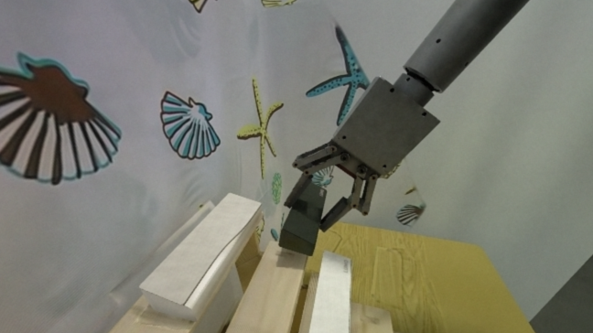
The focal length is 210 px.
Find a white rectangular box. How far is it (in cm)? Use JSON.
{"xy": [188, 271], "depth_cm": 19.9}
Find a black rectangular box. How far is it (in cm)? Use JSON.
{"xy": [296, 222], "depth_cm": 30.1}
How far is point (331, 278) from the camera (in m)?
0.32
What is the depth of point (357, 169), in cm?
28.3
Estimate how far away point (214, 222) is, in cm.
25.6
